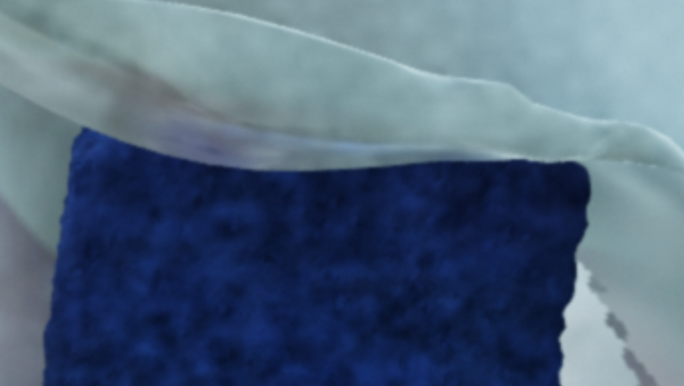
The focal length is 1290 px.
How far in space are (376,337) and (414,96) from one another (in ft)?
0.198

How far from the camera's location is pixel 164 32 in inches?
3.31

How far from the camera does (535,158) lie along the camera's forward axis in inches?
4.20

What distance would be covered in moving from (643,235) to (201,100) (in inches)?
3.37

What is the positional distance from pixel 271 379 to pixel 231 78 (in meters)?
0.069

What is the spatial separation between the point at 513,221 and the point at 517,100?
1.75 inches

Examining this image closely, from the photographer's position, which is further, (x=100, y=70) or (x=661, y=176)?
(x=661, y=176)

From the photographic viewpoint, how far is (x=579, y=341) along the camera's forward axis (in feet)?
0.570

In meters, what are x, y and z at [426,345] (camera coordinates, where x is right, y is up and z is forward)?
(0.010, -0.018, 0.150)

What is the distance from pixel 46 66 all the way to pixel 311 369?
72 mm

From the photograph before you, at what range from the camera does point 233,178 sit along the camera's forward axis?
0.142 metres

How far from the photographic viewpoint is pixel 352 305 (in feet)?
0.486

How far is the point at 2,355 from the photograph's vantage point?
0.164 m

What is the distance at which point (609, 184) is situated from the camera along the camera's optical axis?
0.156m

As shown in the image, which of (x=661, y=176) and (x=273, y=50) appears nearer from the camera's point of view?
(x=273, y=50)

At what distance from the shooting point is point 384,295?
148mm

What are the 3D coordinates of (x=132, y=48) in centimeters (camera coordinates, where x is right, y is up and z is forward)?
(-1.4, 0.9, 8.3)

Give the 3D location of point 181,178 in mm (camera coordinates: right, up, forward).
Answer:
(-18, 2, 141)

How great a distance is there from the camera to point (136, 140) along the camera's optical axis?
96 millimetres

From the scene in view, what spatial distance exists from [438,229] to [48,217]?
0.163 feet
